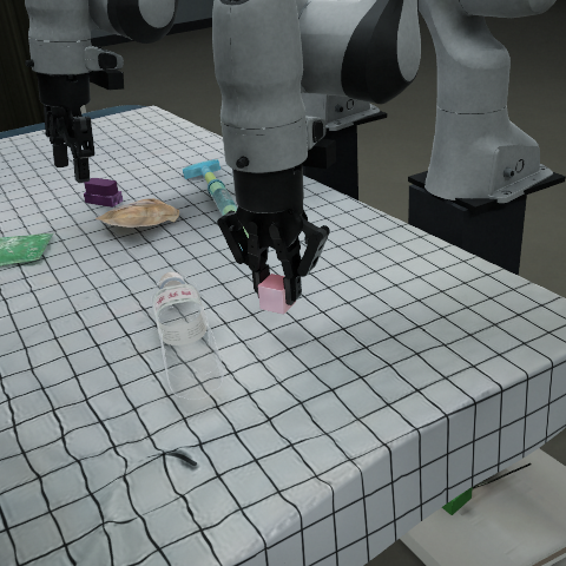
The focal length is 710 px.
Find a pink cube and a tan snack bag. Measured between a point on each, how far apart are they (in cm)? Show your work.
Pink cube: pixel (268, 295), depth ≈ 82.3 cm
Tan snack bag: pixel (160, 212), depth ≈ 114.8 cm
Gap in the image plane ≈ 22.4 cm
Depth gap = 114.8 - 82.3 = 32.5 cm
Distance = √(gap in the image plane² + depth gap²) = √(22.4² + 32.5²) = 39.5 cm
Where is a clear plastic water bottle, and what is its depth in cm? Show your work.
Location: (188, 329)
Opposite edges: (161, 342), (211, 332)
Size in pixels = √((211 - 161)² + (342 - 332)²) = 51 px
Real size ≈ 5.5 cm
Distance from the camera = focal length · real size / size in pixels = 710 · 5.5 / 51 = 76.6 cm
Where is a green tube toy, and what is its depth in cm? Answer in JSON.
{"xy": [222, 197], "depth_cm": 117.1}
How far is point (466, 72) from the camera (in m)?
1.071
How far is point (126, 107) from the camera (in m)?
1.813
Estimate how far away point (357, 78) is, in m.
0.698
